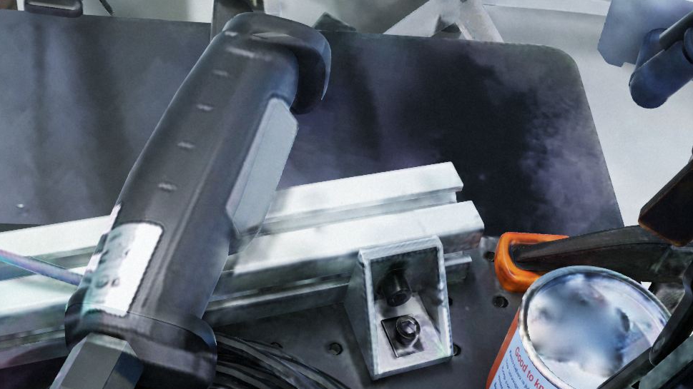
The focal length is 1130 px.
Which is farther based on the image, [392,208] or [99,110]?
[99,110]

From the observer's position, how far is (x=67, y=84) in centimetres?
57.1

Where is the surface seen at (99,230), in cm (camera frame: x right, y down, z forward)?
(-9.7, 1.4, 44.5)

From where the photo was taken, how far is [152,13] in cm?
169.8

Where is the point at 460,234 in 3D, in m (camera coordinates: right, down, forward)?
(0.048, 0.017, 0.474)

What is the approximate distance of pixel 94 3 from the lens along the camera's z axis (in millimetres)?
1693

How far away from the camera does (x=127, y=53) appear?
59.3 centimetres

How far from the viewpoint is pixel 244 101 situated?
18.12 inches

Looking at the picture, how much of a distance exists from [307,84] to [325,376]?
0.464 ft

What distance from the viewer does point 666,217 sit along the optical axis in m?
0.437

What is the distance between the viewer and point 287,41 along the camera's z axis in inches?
19.53

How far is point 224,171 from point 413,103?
0.196 metres

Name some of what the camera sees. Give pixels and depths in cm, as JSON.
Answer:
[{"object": "dark grey handle", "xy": [156, 290], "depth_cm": 37.7}]

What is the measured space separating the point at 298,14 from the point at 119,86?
3.924 ft

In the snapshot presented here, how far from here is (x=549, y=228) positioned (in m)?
0.555

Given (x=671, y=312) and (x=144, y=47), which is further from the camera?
(x=144, y=47)

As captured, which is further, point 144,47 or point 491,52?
point 491,52

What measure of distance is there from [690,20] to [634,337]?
0.239m
